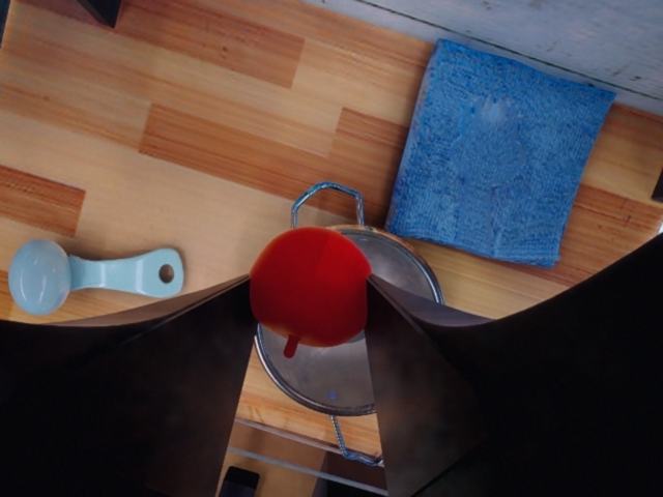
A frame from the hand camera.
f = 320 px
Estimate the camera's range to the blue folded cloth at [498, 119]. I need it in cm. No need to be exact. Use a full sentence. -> The z-distance from the camera to the blue folded cloth at [498, 119] is 17 centimeters.
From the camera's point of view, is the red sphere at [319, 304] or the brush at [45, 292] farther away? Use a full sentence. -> Of the brush at [45, 292] and the red sphere at [319, 304], the one with the larger depth is the brush.
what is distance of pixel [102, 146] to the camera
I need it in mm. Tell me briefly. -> From the lens, pixel [102, 146] is about 179 millimeters away.
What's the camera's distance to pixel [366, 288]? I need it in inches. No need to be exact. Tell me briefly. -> Pixel [366, 288] has a depth from the camera of 4 inches.
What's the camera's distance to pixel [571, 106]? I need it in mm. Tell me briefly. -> The range from the camera to pixel [571, 106] is 170 millimeters.
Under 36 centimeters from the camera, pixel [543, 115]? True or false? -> true
